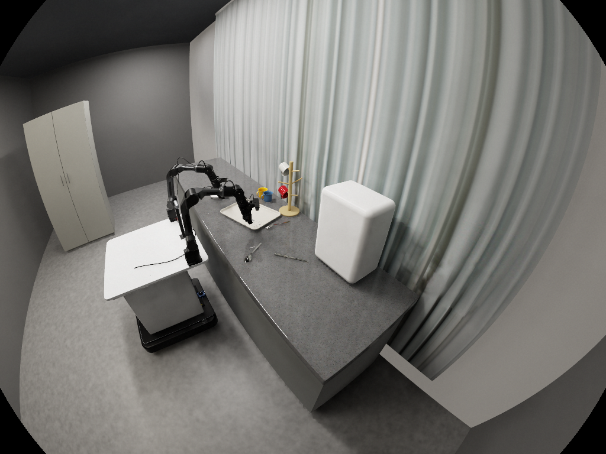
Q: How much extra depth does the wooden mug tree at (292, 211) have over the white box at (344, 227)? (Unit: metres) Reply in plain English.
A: Relative to the white box at (344, 227), the wooden mug tree at (292, 211) is further back by 0.652 m.
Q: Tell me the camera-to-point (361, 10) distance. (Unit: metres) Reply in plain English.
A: The range from the camera to point (361, 10) is 0.787 m.
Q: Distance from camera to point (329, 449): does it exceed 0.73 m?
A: yep
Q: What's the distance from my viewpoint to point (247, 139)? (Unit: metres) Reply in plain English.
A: From the viewpoint of this photo, point (247, 139) is 2.091 m away.
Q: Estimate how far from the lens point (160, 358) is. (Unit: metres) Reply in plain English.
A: Seen from the camera, point (160, 358) lies at a depth of 1.421 m.
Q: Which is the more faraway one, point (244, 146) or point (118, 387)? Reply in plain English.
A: Of point (244, 146) and point (118, 387), the camera is farther from point (244, 146).
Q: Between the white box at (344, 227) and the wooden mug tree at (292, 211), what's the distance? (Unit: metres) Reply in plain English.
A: The distance from the white box at (344, 227) to the wooden mug tree at (292, 211) is 0.710 m.
